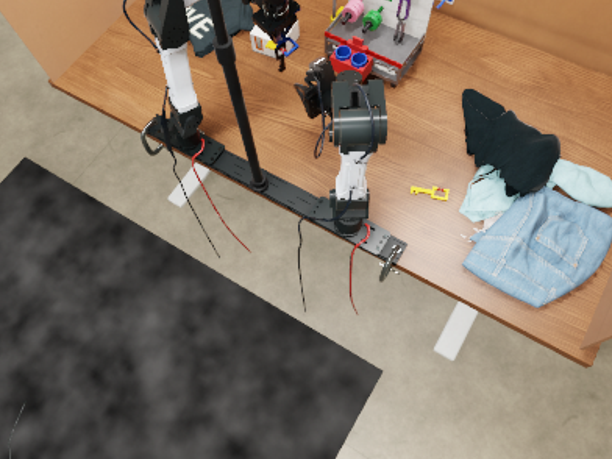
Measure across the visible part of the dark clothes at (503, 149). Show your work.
Actual size ≈ 24.1 cm
Opposite edges: (465, 128), (549, 176)
Size in the image = √((549 - 465)² + (176 - 128)²) = 97 px
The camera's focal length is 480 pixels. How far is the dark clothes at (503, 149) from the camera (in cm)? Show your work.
Distance = focal length · actual size / size in the image = 480 · 24.1 / 97 = 119.3 cm
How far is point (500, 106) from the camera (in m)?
1.290
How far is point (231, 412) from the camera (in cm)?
175.7
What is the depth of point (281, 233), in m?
2.032
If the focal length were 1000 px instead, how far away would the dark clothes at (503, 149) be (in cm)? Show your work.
Distance = focal length · actual size / size in the image = 1000 · 24.1 / 97 = 248.5 cm
